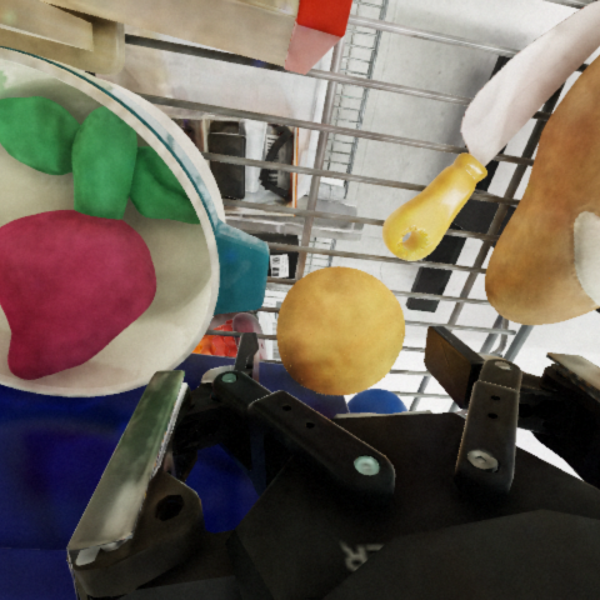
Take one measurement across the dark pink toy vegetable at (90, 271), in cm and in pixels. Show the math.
Real span ≈ 10.1 cm
Edge pixels: (87, 359), (96, 108)
Span in pixels = √((96 − 87)² + (359 − 108)²) = 251 px
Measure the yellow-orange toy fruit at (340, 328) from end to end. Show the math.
Real span ≈ 6.0 cm
Edge pixels: (319, 392), (360, 270)
Span in pixels = √((360 − 319)² + (392 − 270)²) = 129 px
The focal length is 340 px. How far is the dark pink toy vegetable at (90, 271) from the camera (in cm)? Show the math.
Depth = focal length × real span / span in pixels = 340 × 10.1 / 251 = 13.7 cm
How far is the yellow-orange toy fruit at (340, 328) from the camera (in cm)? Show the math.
Depth = focal length × real span / span in pixels = 340 × 6.0 / 129 = 15.8 cm
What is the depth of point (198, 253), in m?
0.18
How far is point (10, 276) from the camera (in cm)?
12.6
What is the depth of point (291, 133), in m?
0.48
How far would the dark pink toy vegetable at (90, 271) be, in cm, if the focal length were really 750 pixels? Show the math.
Depth = focal length × real span / span in pixels = 750 × 10.1 / 251 = 30.2 cm
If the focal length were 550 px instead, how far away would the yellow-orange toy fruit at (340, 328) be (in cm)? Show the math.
Depth = focal length × real span / span in pixels = 550 × 6.0 / 129 = 25.6 cm
